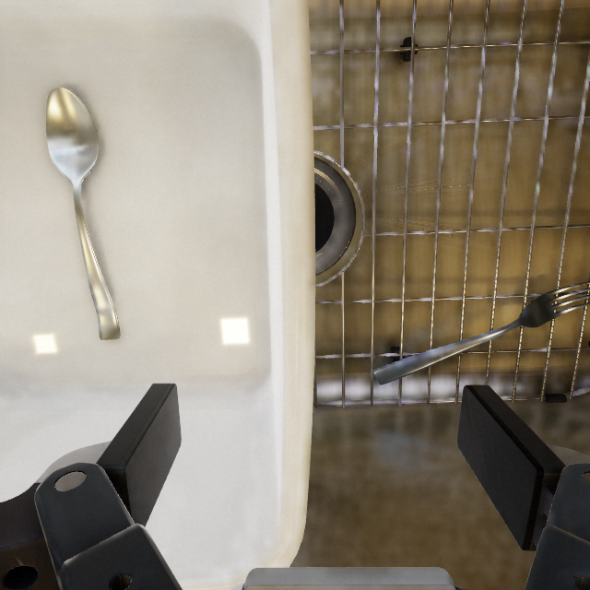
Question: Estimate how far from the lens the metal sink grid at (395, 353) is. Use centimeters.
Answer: Roughly 37.3 centimeters.

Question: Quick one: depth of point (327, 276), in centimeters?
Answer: Roughly 38.5 centimeters.

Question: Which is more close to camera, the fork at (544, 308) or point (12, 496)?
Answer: Point (12, 496).

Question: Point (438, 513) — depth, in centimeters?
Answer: Roughly 27.7 centimeters.

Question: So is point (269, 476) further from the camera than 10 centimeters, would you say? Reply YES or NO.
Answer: YES.

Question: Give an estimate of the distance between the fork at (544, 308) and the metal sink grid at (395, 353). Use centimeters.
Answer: Roughly 13.4 centimeters.

